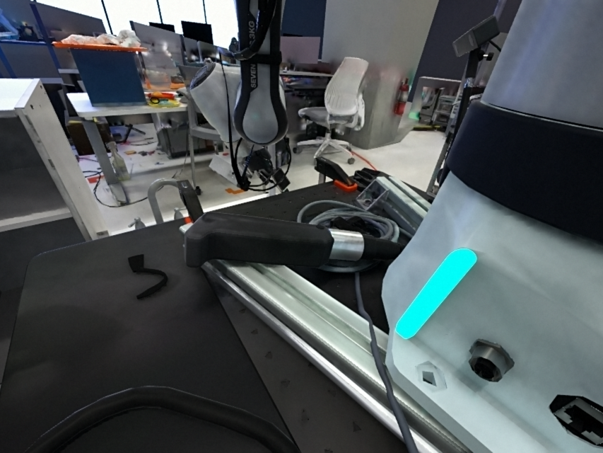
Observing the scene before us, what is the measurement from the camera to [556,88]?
0.289 feet

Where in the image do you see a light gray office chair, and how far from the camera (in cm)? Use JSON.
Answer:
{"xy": [336, 94], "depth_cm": 227.6}

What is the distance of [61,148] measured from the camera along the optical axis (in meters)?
0.480

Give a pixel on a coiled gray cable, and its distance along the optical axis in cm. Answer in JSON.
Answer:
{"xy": [344, 267], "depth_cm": 27.5}

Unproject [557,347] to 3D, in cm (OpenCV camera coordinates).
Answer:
(10.6, 5.0, 10.0)

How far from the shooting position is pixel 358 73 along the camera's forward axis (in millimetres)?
2199

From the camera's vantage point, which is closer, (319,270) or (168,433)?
(168,433)

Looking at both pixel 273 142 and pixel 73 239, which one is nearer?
pixel 273 142

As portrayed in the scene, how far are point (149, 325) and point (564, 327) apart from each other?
0.284 m

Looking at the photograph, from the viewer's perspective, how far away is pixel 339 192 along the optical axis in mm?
455

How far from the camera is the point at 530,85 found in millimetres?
96

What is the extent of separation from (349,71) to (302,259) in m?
2.345

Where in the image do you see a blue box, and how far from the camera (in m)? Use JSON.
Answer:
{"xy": [108, 77], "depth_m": 1.415}

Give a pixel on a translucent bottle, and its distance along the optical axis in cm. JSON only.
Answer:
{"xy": [120, 170], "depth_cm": 193.3}

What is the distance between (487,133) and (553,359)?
10.1 centimetres

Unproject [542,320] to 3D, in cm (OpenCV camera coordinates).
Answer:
(10.0, 3.9, 10.1)

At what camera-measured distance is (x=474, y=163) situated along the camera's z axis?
4.63 inches

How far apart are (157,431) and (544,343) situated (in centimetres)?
22.8

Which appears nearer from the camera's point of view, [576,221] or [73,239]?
[576,221]

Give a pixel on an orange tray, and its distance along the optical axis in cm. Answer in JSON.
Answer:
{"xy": [109, 47], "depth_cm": 136.9}

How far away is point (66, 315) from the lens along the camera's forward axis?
0.240m

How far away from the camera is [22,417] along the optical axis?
6.92 inches
